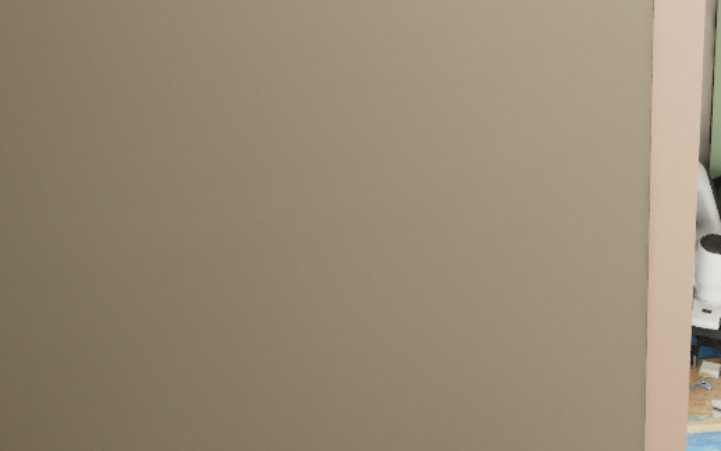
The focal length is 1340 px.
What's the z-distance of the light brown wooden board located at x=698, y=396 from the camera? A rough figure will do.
10 feet
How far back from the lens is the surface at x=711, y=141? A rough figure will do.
11 feet
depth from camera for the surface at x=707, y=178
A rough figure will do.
10 feet
